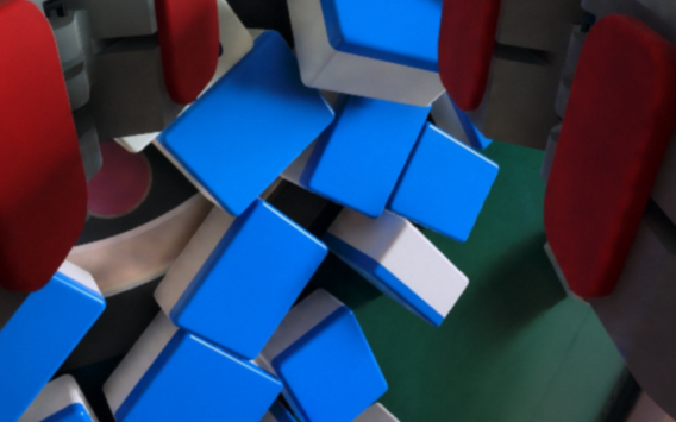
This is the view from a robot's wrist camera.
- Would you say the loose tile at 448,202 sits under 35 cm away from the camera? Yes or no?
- yes
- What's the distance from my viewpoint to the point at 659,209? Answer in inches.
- 2.4 in
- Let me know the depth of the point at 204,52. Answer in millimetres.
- 123 mm
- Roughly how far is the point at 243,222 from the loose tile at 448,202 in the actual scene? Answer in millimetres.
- 82 mm
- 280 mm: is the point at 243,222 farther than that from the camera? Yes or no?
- no
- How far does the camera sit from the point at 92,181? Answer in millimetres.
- 170 mm
